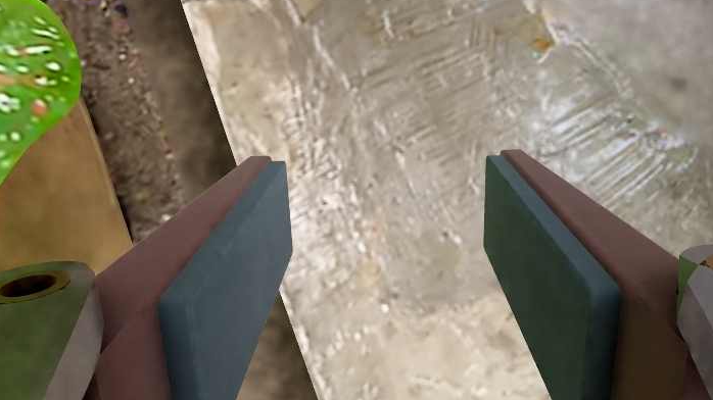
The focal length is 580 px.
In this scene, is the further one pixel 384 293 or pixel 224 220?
pixel 384 293

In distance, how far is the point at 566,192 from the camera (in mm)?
82

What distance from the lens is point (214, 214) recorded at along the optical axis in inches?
3.09

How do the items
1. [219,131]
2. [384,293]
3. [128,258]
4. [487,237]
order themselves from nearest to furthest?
1. [128,258]
2. [487,237]
3. [384,293]
4. [219,131]

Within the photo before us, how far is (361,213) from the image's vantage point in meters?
0.330

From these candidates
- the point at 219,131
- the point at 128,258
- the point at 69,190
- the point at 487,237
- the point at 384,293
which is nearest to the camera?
the point at 128,258

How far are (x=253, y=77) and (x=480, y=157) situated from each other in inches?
5.51

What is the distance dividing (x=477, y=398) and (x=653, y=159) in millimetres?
171

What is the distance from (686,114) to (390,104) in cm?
17.4

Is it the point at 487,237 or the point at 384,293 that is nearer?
the point at 487,237

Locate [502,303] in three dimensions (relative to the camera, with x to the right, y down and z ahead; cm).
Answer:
(8.3, 5.9, 32.2)

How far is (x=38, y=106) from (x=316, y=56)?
161mm

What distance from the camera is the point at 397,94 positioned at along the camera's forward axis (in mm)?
335

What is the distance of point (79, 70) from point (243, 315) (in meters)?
0.193

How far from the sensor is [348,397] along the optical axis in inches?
12.63

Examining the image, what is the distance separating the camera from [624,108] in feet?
1.083

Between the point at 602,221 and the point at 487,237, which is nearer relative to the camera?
the point at 602,221

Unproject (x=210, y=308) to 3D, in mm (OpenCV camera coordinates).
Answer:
(-16, 12, 63)

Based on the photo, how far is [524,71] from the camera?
1.096ft

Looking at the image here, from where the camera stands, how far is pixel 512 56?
0.335 metres

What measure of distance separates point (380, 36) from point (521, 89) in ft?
0.290

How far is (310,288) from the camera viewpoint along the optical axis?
0.327 metres

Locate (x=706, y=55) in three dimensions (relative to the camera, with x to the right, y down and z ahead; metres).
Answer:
(0.208, -0.086, 0.331)
